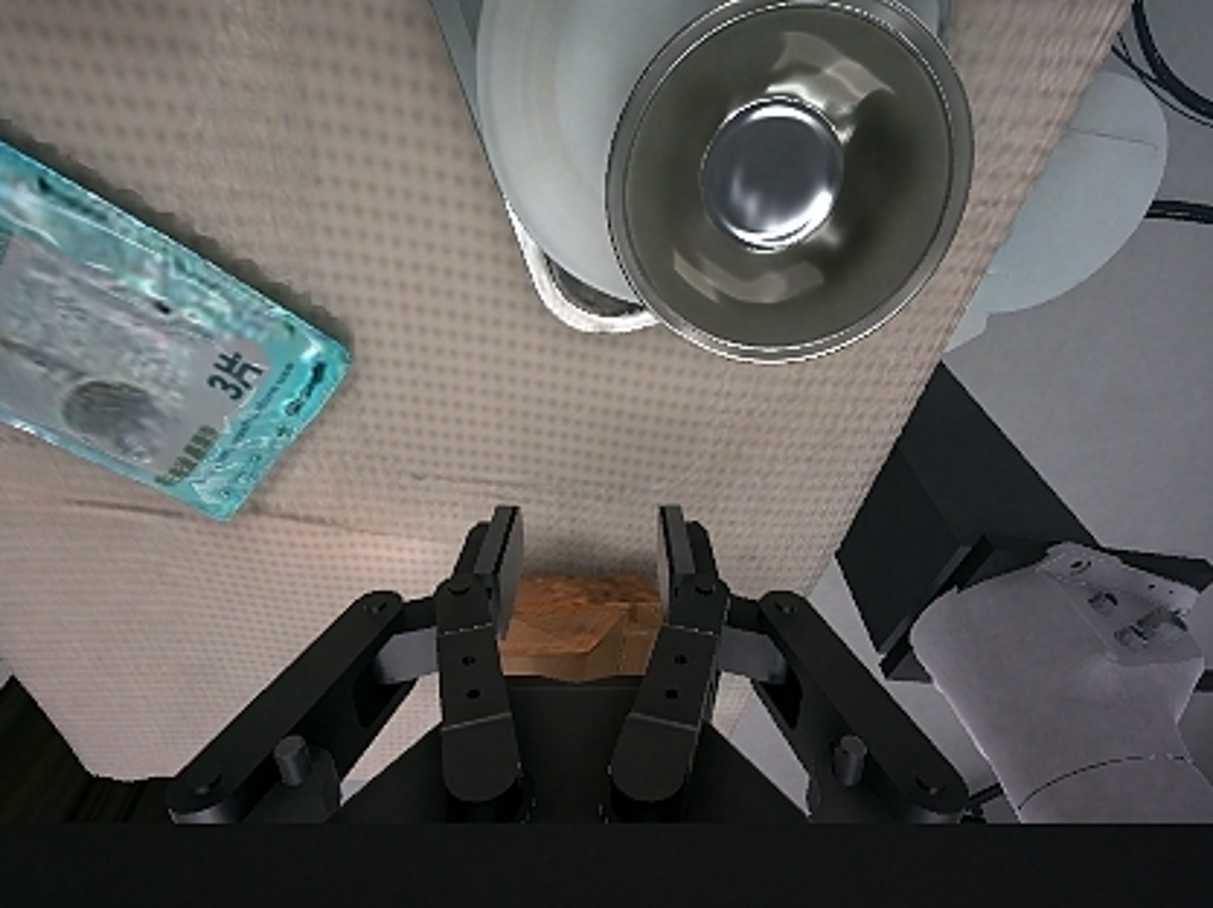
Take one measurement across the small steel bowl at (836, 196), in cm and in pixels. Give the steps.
Actual size ≈ 13.6 cm
Edges: (605, 181), (970, 181)
Apparent size = 970 - 605 = 365 px
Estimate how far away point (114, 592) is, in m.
0.461
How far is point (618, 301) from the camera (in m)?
0.327
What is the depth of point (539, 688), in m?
0.129
